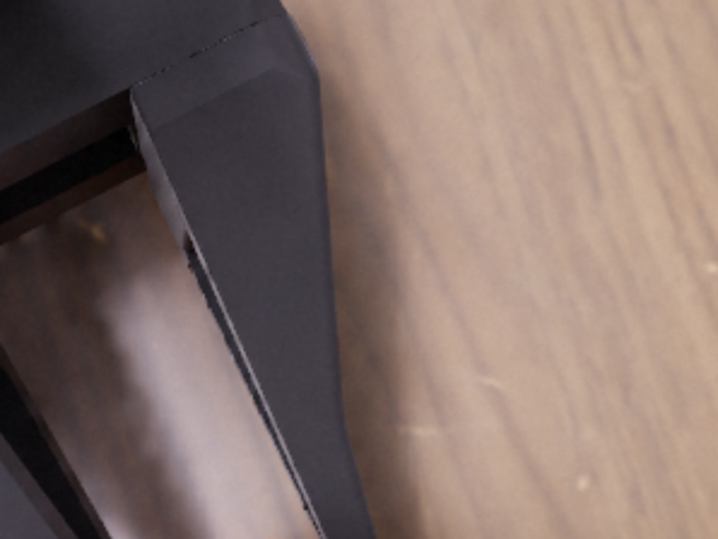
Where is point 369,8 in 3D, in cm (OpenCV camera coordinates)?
(0.2, -4.7, 22.7)

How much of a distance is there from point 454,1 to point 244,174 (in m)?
0.10

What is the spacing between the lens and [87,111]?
0.13m

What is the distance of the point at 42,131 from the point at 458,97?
0.360 ft

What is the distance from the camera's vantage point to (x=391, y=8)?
0.744 ft

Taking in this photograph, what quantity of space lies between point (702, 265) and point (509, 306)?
0.116 ft

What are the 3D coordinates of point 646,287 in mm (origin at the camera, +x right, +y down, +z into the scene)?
(51, 3, 219)

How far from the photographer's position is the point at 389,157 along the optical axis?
221mm

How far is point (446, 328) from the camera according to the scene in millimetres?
215

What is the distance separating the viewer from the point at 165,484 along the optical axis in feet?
0.68

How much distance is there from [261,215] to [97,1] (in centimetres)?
2.9

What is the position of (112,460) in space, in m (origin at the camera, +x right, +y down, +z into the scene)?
(-0.043, 0.033, 0.207)

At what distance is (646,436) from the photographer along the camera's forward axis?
0.21 m

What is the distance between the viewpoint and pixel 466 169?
221 mm

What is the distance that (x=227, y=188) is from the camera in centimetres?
13.4

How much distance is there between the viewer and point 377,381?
21.3cm
